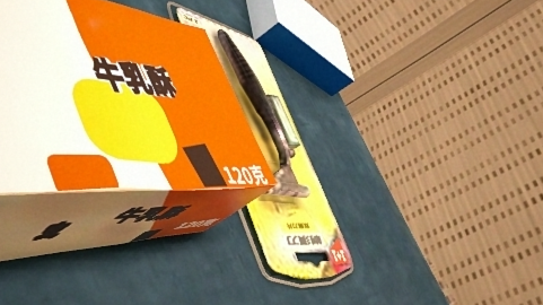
Say which is nearer to the lens: the razor near [287, 227] or pixel [142, 24].
=> Pixel [142, 24].
I need to know which of pixel [219, 215] and pixel [149, 83] is farther from the camera.
=> Pixel [219, 215].
How much is the distance from the razor near [287, 227] to pixel [166, 170]? Write numbers in words.
=> Fifteen centimetres.
